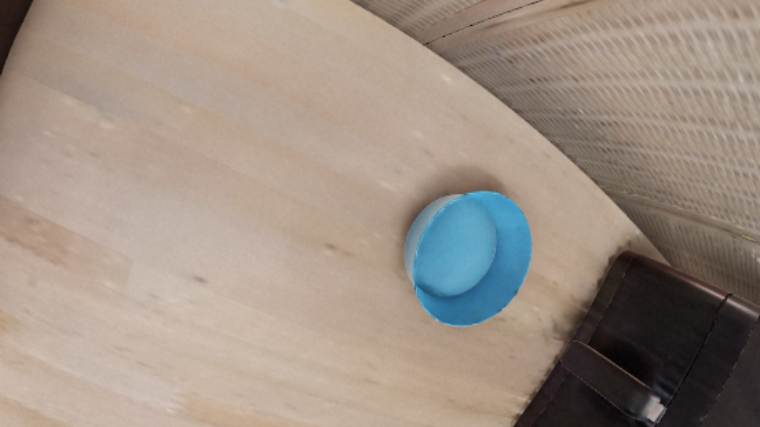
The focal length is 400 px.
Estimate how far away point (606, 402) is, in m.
0.36
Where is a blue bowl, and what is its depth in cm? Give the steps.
Position in the image: (466, 238)
Endpoints: (468, 192), (468, 326)
Size in pixels = 326 − 192 = 134 px
Physical size ≈ 11.6 cm
Distance = focal length × physical size / size in pixels = 400 × 11.6 / 134 = 34.6 cm
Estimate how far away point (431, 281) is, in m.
0.36
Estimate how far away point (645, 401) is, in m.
0.28
